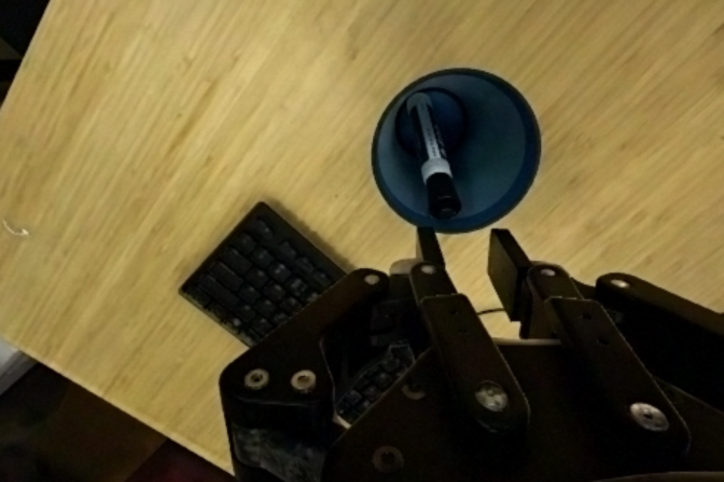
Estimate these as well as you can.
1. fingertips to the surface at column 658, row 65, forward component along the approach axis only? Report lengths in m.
0.163 m
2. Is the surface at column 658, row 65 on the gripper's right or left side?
right
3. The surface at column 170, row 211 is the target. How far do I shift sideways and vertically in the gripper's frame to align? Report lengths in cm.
left: 22.7 cm, then down: 4.5 cm
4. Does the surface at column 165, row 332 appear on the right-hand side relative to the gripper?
no
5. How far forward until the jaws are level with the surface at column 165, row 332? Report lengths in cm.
16.6 cm
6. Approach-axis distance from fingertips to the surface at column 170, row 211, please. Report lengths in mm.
164 mm
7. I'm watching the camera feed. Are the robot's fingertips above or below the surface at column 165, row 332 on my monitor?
above
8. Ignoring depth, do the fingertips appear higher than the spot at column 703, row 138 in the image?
no
